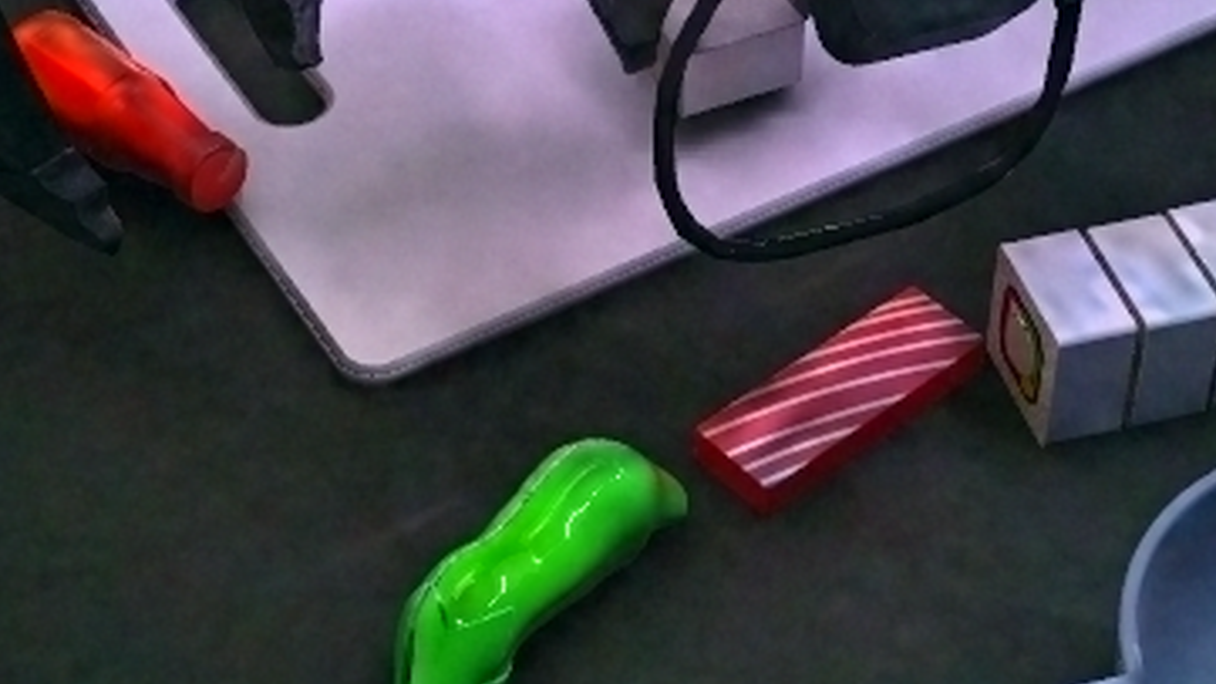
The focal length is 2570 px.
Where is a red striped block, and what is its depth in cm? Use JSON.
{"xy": [789, 432], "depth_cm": 62.5}
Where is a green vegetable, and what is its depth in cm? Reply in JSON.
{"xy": [601, 510], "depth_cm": 58.2}
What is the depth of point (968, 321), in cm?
67.3
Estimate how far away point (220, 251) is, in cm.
69.2
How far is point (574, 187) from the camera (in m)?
0.703
